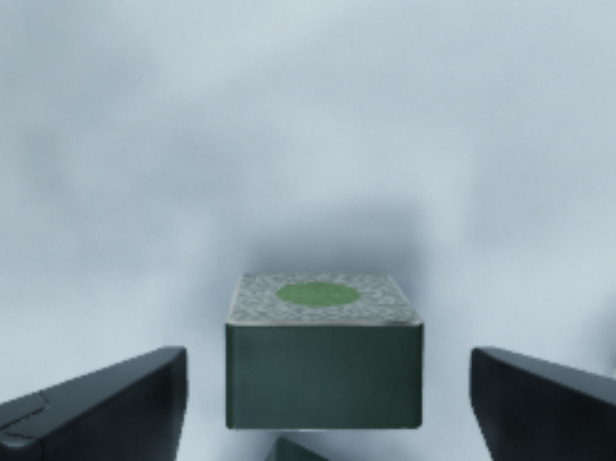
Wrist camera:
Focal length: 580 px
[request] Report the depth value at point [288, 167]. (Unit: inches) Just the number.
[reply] 5.6
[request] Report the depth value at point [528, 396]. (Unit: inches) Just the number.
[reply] 3.3
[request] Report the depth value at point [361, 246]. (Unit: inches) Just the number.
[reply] 5.7
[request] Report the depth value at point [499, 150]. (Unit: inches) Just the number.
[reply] 5.6
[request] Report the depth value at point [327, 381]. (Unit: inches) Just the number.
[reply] 4.3
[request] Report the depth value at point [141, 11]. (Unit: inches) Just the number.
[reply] 5.2
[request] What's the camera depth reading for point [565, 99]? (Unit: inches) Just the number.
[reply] 5.6
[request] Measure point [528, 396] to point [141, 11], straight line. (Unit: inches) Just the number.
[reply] 4.5
